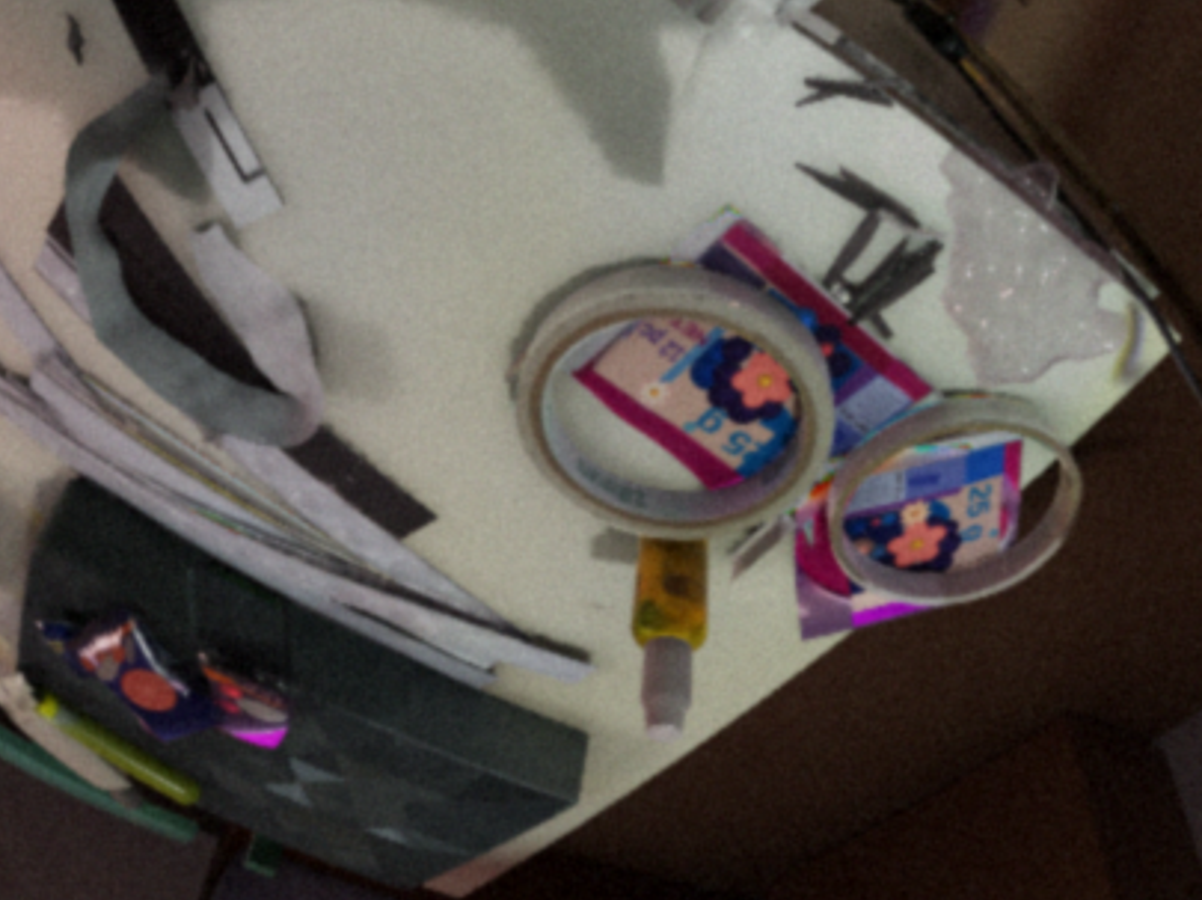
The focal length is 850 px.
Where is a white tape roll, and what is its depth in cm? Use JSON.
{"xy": [871, 458], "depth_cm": 25.3}
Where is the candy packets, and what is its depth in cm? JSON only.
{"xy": [173, 717], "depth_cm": 28.2}
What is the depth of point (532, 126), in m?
0.210
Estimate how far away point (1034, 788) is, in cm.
160.6
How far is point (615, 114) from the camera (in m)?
0.208
